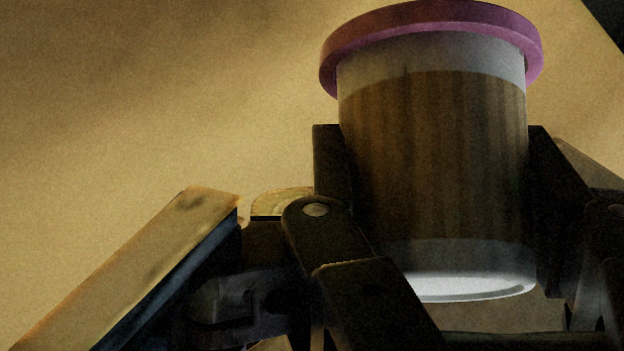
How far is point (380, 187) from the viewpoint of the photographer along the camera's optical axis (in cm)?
14.6

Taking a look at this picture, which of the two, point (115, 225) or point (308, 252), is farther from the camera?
point (115, 225)

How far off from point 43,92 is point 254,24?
0.191ft

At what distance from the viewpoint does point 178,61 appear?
179 mm

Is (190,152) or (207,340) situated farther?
(190,152)

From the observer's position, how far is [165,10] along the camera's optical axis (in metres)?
0.165

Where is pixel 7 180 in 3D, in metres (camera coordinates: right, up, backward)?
(-0.068, -0.001, -0.165)

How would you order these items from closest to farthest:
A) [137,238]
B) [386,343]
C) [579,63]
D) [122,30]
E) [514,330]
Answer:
[386,343]
[137,238]
[122,30]
[514,330]
[579,63]

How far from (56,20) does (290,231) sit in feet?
0.220

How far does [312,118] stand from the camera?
240mm

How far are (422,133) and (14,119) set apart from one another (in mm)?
85

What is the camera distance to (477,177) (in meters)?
0.142

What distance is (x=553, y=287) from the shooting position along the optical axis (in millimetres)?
144

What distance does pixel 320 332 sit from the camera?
0.346 ft

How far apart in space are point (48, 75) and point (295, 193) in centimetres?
5.8

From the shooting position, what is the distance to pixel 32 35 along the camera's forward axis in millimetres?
145

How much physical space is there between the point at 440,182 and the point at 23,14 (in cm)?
8.6

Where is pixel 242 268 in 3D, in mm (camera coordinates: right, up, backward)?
(-11, -15, -120)

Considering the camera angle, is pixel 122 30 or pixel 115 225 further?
pixel 115 225

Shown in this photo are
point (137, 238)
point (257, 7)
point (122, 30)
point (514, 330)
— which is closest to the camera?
point (137, 238)

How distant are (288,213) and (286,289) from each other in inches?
0.52

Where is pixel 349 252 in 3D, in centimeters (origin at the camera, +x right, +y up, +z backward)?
(0.6, -1.2, -11.4)

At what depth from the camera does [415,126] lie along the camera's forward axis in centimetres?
14.5
